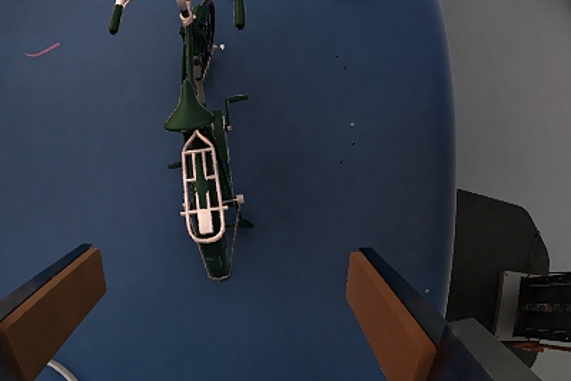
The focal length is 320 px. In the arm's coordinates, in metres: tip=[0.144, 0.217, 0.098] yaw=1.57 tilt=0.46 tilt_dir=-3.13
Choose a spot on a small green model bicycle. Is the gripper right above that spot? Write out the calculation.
Small green model bicycle: pixel (208, 188)
Spot straight below the gripper: (240, 275)
Gap right in the picture ≈ -0.009 m
Gap up in the picture ≈ 0.034 m
Picture right, in the arm's axes = (cos(yaw), sin(yaw)) = (cos(1.57), sin(1.57)) = (0.001, 1.000)
Picture up, in the arm's axes = (-sin(yaw), cos(yaw)) = (-1.000, 0.001)
Move = gap right × picture right + gap up × picture up = -0.009 × (0.001, 1.000) + 0.034 × (-1.000, 0.001) = (-0.034, -0.009) m
New position = tip + move = (0.144, 0.217) + (-0.034, -0.009) = (0.110, 0.208) m
Distance to move = √((-0.034)² + (-0.009)²) = 0.035 m
Lined up (within 0.02 m)? 0.035 ≥ 0.02, so no
